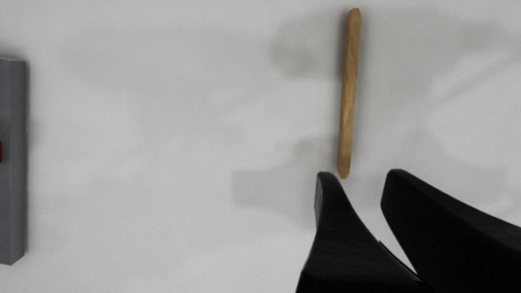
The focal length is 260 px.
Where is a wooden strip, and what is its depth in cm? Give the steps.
Position in the image: (348, 121)
Edge pixels: (341, 178), (354, 8)
Apparent span = √((354 − 341)² + (178 − 8)²) = 170 px
Actual span ≈ 8.1 cm
Depth = focal length × actual span / apparent span = 260 × 8.1 / 170 = 12.4 cm
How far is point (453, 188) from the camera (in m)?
0.15
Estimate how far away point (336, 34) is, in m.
0.12
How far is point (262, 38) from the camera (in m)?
0.12
